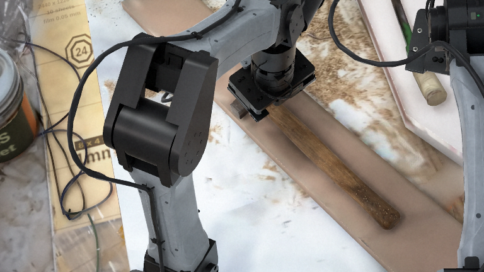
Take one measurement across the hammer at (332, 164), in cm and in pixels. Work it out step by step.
Physical size ≈ 2.9 cm
Edges: (324, 173), (339, 158)
Size in the image = √((339 - 324)² + (173 - 158)²) = 21 px
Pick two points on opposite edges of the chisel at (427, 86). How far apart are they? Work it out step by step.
Physical size ≈ 2.9 cm
Edges: (420, 91), (439, 80)
Size in the image = √((439 - 420)² + (91 - 80)²) = 22 px
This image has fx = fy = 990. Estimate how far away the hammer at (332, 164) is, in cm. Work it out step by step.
Distance = focal length · physical size / size in the image = 990 · 2.9 / 21 = 136.7 cm
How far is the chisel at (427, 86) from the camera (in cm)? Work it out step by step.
Distance = focal length · physical size / size in the image = 990 · 2.9 / 22 = 130.5 cm
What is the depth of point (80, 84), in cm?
96.7
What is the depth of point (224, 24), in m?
1.068
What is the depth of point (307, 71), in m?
1.329
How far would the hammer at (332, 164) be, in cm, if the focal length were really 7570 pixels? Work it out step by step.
Distance = focal length · physical size / size in the image = 7570 · 2.9 / 21 = 1045.4 cm
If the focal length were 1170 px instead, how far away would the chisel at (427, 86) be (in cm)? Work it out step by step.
Distance = focal length · physical size / size in the image = 1170 · 2.9 / 22 = 154.2 cm
